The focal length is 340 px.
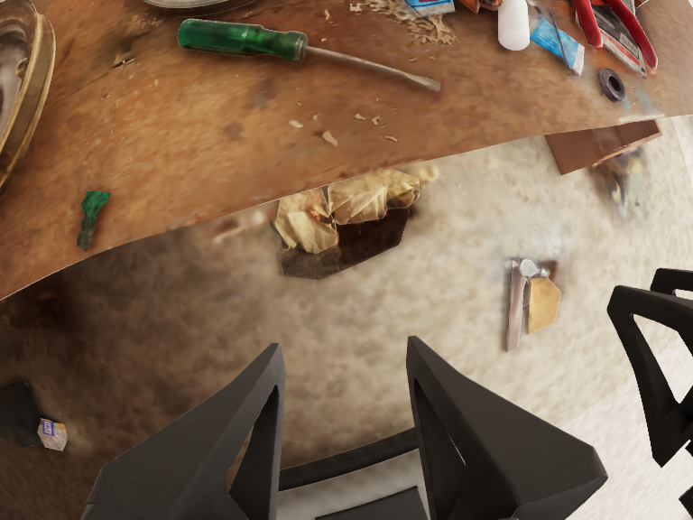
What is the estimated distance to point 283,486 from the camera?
0.59 metres

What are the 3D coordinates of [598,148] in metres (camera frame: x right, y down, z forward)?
(0.584, -0.258, 0.617)

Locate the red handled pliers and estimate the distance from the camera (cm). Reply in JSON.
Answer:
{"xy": [614, 4], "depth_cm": 22.9}

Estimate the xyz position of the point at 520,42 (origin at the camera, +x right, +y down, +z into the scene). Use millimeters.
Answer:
(146, -182, 222)

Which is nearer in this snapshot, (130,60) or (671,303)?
(671,303)

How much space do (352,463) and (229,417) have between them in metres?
0.66

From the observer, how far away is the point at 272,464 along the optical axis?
8.9cm

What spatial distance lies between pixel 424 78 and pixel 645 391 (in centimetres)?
22.8

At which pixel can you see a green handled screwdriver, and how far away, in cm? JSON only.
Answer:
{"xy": [293, 42], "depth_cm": 19.8}

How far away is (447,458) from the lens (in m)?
0.09

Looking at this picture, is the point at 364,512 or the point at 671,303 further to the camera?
the point at 364,512

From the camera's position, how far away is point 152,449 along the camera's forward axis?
5.1cm

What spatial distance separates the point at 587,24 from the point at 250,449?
1.364ft

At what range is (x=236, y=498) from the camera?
0.265 ft

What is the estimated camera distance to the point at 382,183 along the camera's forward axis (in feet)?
2.22

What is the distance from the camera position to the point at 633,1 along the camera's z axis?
10.23 inches

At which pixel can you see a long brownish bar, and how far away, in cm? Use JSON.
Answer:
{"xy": [515, 297], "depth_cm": 74.4}

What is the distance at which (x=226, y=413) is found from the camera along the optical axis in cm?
6.6

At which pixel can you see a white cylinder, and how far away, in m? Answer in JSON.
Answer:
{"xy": [514, 19], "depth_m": 0.211}

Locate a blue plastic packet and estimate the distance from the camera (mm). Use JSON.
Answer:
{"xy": [571, 47], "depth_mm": 235}

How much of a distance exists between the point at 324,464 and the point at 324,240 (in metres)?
0.46

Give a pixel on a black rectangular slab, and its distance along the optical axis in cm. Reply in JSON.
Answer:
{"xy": [25, 428], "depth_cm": 61.1}

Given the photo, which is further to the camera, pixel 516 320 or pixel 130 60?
pixel 516 320
